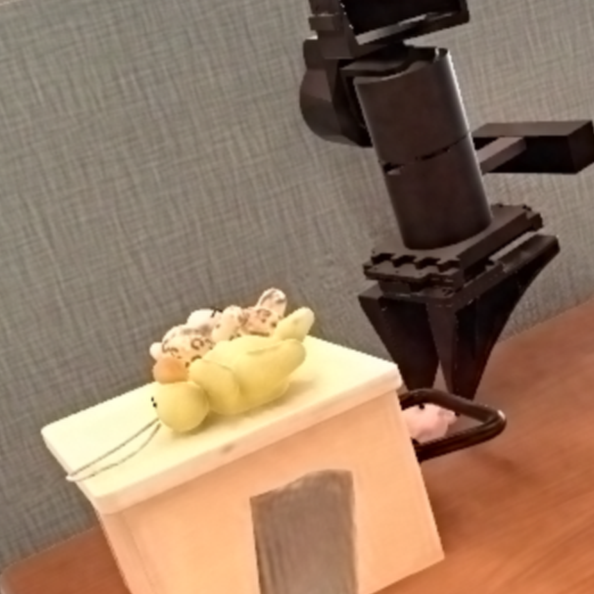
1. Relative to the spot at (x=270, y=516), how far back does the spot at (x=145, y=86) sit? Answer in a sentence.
That's about 23.7 cm.
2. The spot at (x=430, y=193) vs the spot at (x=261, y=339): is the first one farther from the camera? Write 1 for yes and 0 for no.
1
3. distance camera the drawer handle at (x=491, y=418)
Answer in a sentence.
I'd say 55.8 cm.
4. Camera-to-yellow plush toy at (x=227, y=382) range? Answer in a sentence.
It's 49.7 cm away.
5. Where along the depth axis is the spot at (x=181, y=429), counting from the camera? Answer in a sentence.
The depth is 50.5 cm.
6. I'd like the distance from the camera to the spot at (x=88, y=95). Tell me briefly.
72.1 cm, roughly.
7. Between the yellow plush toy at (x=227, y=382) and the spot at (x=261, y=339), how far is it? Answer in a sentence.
The distance is about 3.1 cm.
